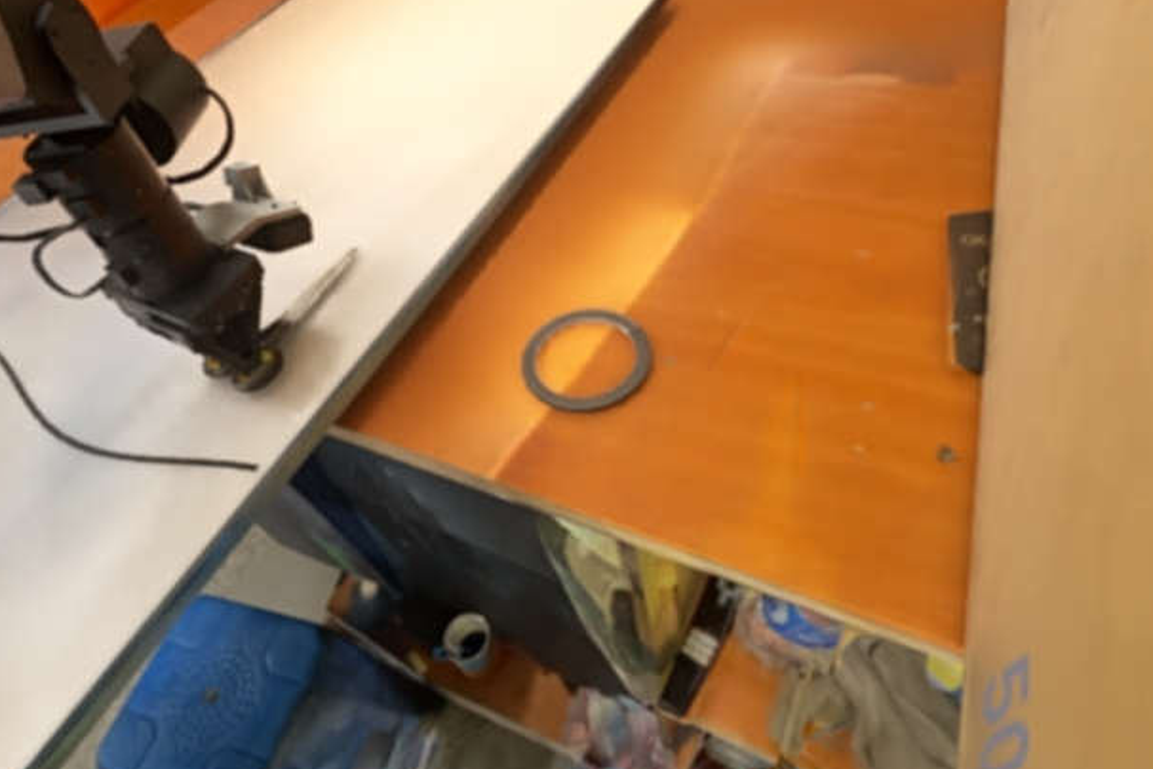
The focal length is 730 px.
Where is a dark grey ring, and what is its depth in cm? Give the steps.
Pixel: (548, 396)
Edge pixels: (521, 360), (652, 360)
Apparent span = 652 - 521 = 131 px
Physical span: about 9.8 cm
Distance = focal length * physical span / apparent span = 730 * 9.8 / 131 = 54.6 cm
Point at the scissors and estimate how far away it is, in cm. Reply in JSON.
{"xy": [303, 303], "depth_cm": 59.1}
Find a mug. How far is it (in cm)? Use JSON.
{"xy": [463, 650], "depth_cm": 146.4}
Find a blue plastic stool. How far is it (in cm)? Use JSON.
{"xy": [229, 754], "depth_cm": 105.2}
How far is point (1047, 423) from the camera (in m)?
0.34
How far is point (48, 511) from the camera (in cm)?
50.8
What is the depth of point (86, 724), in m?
0.41
